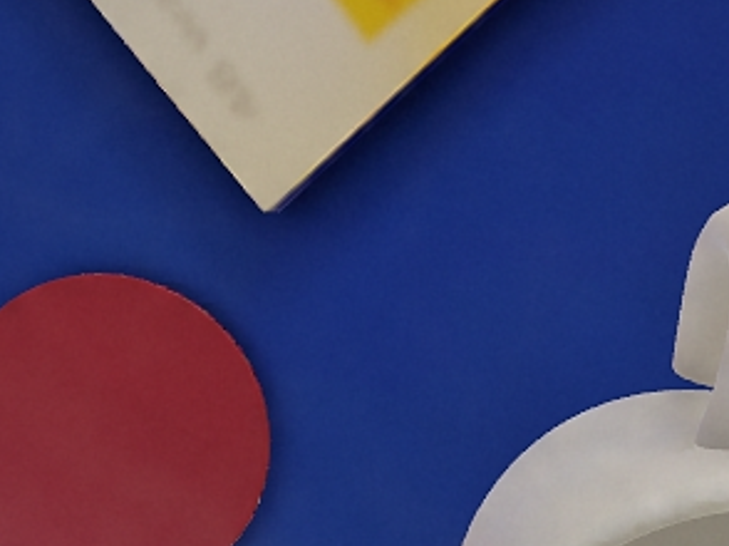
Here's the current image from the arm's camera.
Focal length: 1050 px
Estimate how far the spot at (48, 477) lies from the red round coaster at (135, 390) in the physical scene. Answer: 35 millimetres
Estimate how far the spot at (638, 237) lies from the spot at (631, 336) in the physical scene. Answer: 26 millimetres
Estimate how far the spot at (526, 393) lies from the spot at (97, 373) in the physical scene. Answer: 116 millimetres
Estimate how far the spot at (271, 356) lies from the spot at (450, 502) in the physical scene. Answer: 63 millimetres
How far back from the lens is the red round coaster at (135, 390)? Answer: 294 millimetres
I'd like the distance from the camera to the spot at (631, 336). Answer: 274 millimetres
